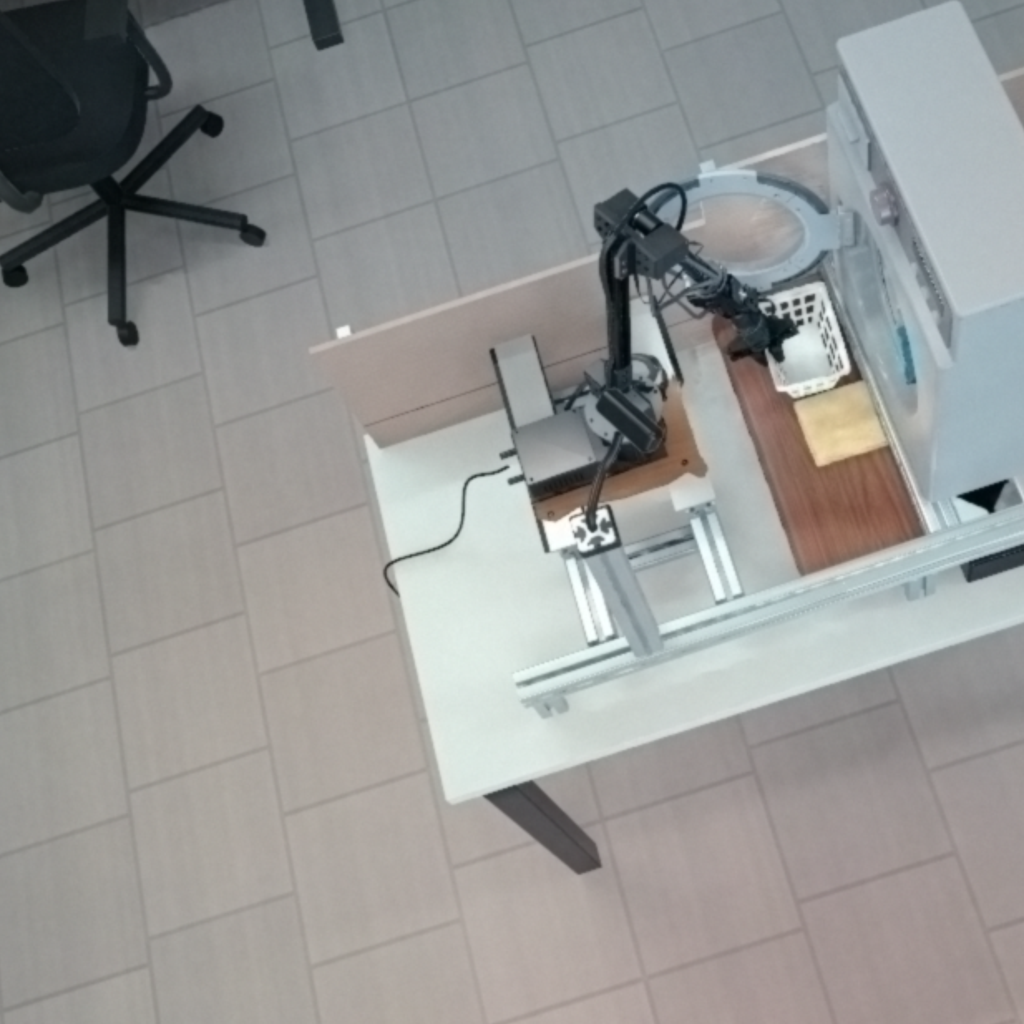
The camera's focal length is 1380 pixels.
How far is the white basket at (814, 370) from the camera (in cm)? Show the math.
Physical size: about 14.5 cm
Edges: (788, 290), (817, 391)
Size in the image = sqrt((817 - 788)^2 + (391 - 290)^2) = 105 px
Depth = focal length * physical size / size in the image = 1380 * 14.5 / 105 = 190.6 cm
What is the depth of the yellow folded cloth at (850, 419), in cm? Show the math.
Physical size: about 10.2 cm
Edges: (804, 435), (876, 411)
Size in the image = sqrt((876 - 804)^2 + (435 - 411)^2) = 76 px
Depth = focal length * physical size / size in the image = 1380 * 10.2 / 76 = 185.2 cm
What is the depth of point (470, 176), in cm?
322.3
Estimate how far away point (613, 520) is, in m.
1.46
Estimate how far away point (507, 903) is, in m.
2.60
